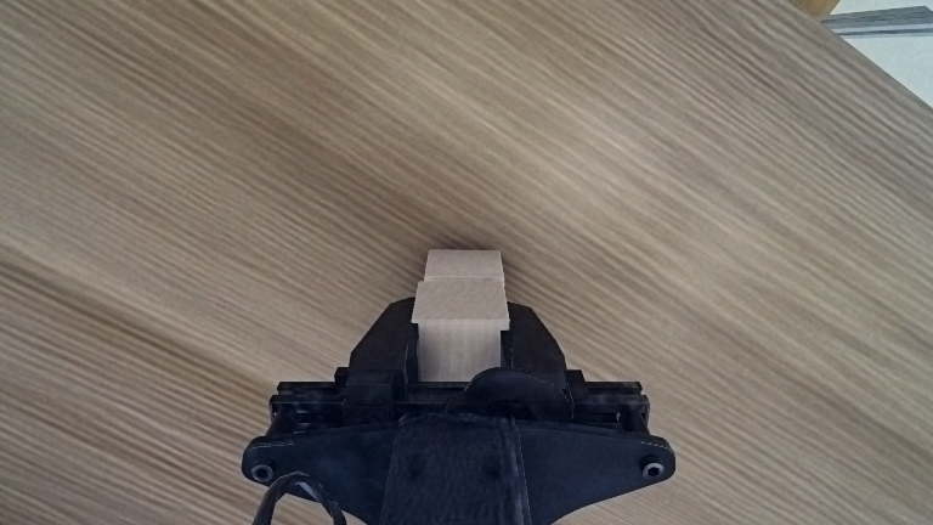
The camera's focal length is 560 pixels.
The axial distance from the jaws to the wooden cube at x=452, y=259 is 1.0 in.
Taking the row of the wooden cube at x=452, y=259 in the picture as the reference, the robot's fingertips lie below it.
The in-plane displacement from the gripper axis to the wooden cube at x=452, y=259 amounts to 0.1 in to the left and 0.7 in up.
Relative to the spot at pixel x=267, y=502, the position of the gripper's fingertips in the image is higher.
